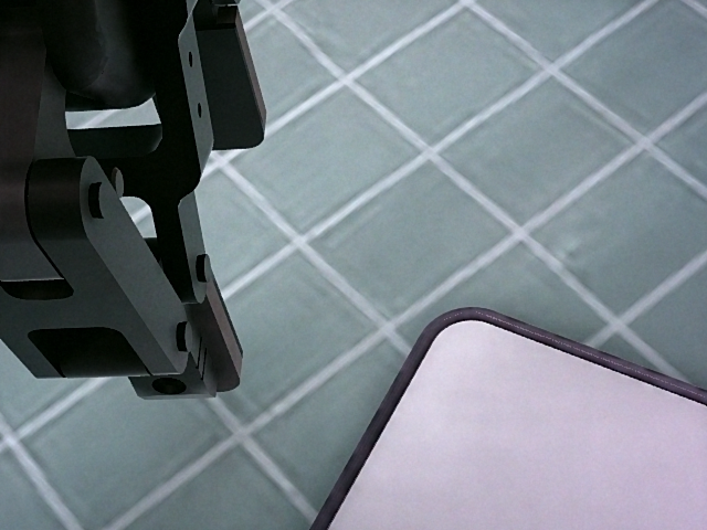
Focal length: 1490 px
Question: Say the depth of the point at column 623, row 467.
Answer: 14.0 inches

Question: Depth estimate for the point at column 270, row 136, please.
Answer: 17.1 inches

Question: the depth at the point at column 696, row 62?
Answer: 17.1 inches

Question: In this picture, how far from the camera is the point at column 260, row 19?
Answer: 18.2 inches

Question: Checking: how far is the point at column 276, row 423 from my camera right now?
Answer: 15.0 inches

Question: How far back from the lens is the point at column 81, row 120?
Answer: 17.6 inches

